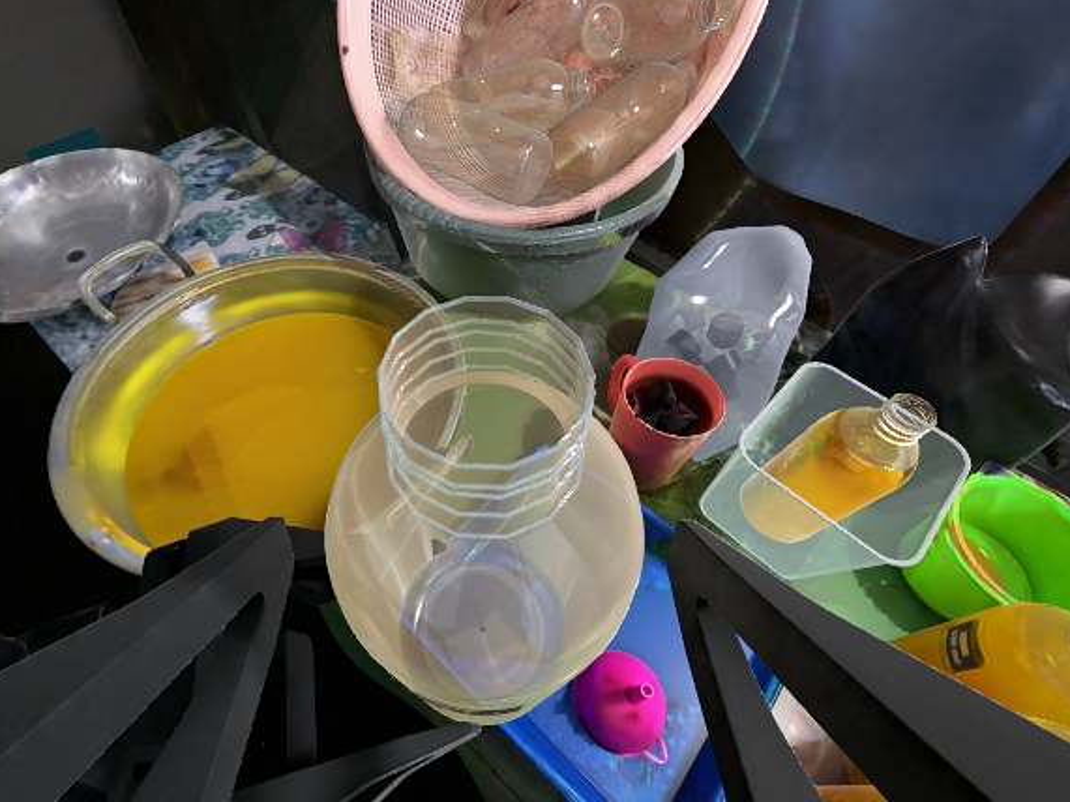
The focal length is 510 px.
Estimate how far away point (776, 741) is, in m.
0.082
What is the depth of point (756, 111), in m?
0.522
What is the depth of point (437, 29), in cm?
55.4
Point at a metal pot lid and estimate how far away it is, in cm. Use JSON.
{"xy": [2, 255], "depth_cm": 56.8}
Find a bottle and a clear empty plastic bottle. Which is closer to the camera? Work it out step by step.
Bottle: at (422, 540), depth ~ 7.3 cm
Clear empty plastic bottle: at (518, 163), depth ~ 41.6 cm
Comparison: 7.3 < 41.6
Closer to the camera: bottle
